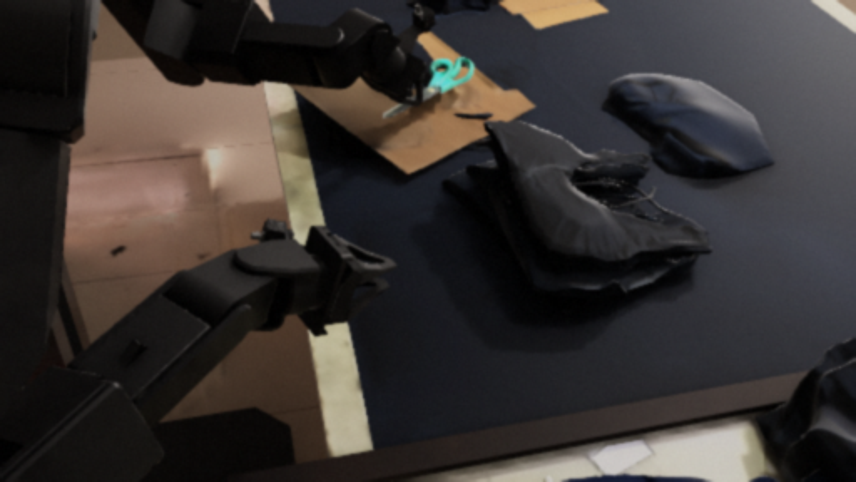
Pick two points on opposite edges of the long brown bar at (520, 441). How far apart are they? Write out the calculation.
Actual span ≈ 3.8 cm
Opposite edges: (517, 423), (523, 456)
Apparent span = √((523 − 517)² + (456 − 423)²) = 34 px
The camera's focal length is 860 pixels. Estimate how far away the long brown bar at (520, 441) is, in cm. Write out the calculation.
Depth = focal length × actual span / apparent span = 860 × 3.8 / 34 = 96.1 cm
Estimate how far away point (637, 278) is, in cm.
111.3
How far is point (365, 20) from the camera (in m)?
1.189
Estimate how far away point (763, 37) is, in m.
1.723
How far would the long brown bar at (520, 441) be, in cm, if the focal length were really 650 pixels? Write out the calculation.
Depth = focal length × actual span / apparent span = 650 × 3.8 / 34 = 72.6 cm
